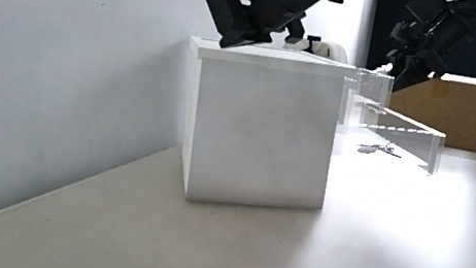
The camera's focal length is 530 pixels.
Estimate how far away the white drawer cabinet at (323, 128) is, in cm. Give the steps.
Real size ≈ 43.3 cm
Edge pixels: (184, 117), (444, 138)
Size in the image = √((444 - 184)² + (138 - 117)²) = 261 px
Depth = focal length × real size / size in the image = 530 × 43.3 / 261 = 87.9 cm
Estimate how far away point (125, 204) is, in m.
0.762
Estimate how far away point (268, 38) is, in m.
0.802
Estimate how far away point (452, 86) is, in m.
1.553
